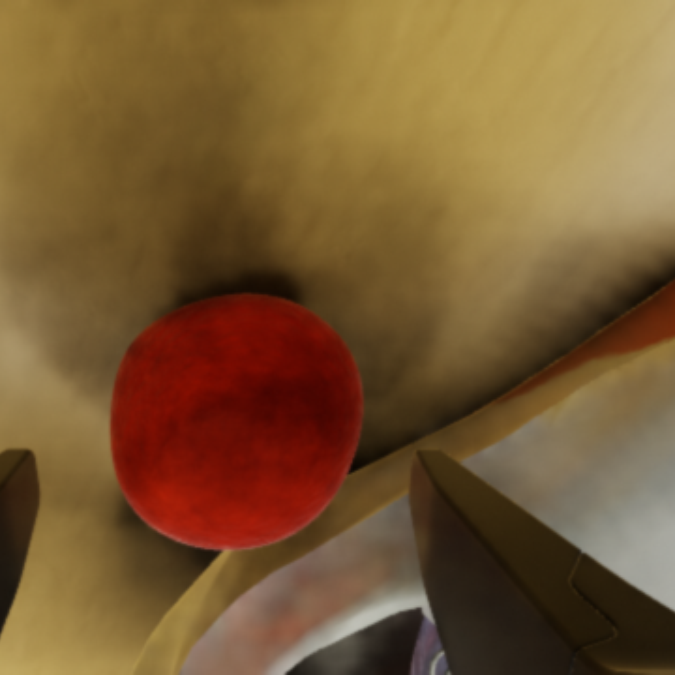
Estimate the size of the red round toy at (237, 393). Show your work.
Real size: about 4.2 cm
Endpoints: (237, 294), (237, 549)
Apparent size = 549 - 294 = 255 px
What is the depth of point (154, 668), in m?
0.173
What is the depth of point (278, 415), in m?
0.111
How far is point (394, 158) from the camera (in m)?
0.123
